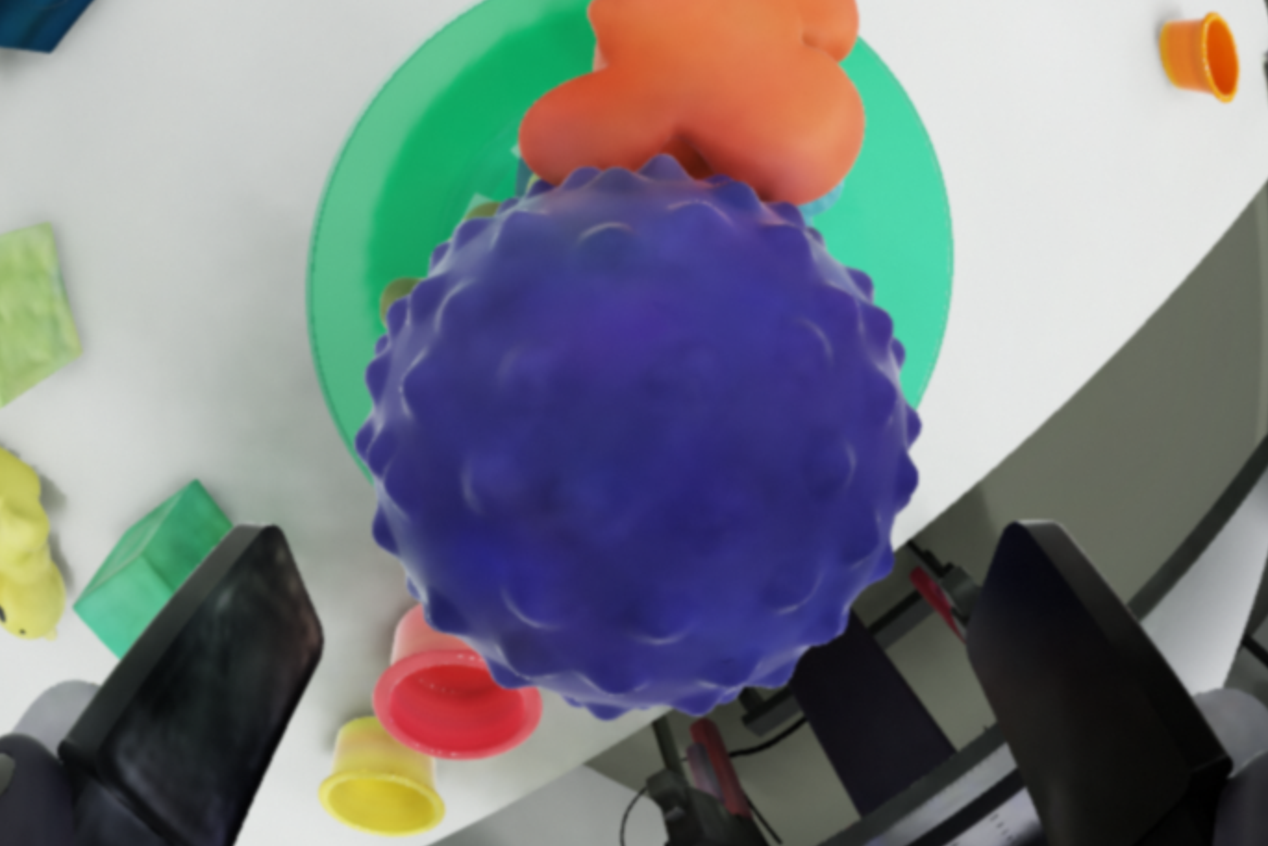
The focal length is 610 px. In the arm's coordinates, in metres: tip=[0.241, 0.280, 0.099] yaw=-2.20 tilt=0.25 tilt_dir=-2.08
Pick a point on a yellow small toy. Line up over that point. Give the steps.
Yellow small toy: pixel (6, 497)
Spot straight below the gripper: (583, 376)
Offset right in the picture ≈ -0.242 m
Offset up in the picture ≈ -0.036 m
Picture right, in the arm's axes = (cos(yaw), sin(yaw)) = (cos(-2.20), sin(-2.20)) = (-0.589, -0.808)
Picture up, in the arm's axes = (-sin(yaw), cos(yaw)) = (0.808, -0.589)
Move = offset right × picture right + offset up × picture up = -0.242 × (-0.589, -0.808) + (-0.036) × (0.808, -0.589) = (0.113, 0.217) m
Target = tip + move = (0.241, 0.280) + (0.113, 0.217) = (0.354, 0.497) m
Length of the move = √(0.113² + 0.217²) = 0.245 m
Lined up already (within 0.02 m)? 0.245 ≥ 0.02, so no
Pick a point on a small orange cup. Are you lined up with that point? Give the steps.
Small orange cup: pixel (1213, 58)
Spot straight below the gripper: (583, 376)
Offset right in the picture ≈ 0.355 m
Offset up in the picture ≈ 0.160 m
Picture right, in the arm's axes = (cos(yaw), sin(yaw)) = (cos(-2.20), sin(-2.20)) = (-0.589, -0.808)
Picture up, in the arm's axes = (-sin(yaw), cos(yaw)) = (0.808, -0.589)
Move = offset right × picture right + offset up × picture up = 0.355 × (-0.589, -0.808) + 0.160 × (0.808, -0.589) = (-0.080, -0.381) m
Target = tip + move = (0.241, 0.280) + (-0.080, -0.381) = (0.161, -0.101) m
Length of the move = √((-0.080)² + (-0.381)²) = 0.389 m
Lined up (within 0.02 m)? 0.389 ≥ 0.02, so no
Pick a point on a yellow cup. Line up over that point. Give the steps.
Yellow cup: pixel (406, 804)
Spot straight below the gripper: (583, 376)
Offset right in the picture ≈ -0.108 m
Offset up in the picture ≈ -0.243 m
Picture right, in the arm's axes = (cos(yaw), sin(yaw)) = (cos(-2.20), sin(-2.20)) = (-0.589, -0.808)
Picture up, in the arm's axes = (-sin(yaw), cos(yaw)) = (0.808, -0.589)
Move = offset right × picture right + offset up × picture up = -0.108 × (-0.589, -0.808) + (-0.243) × (0.808, -0.589) = (-0.133, 0.230) m
Target = tip + move = (0.241, 0.280) + (-0.133, 0.230) = (0.108, 0.510) m
Length of the move = √((-0.133)² + 0.230²) = 0.266 m
Lined up already (within 0.02 m)? 0.266 ≥ 0.02, so no
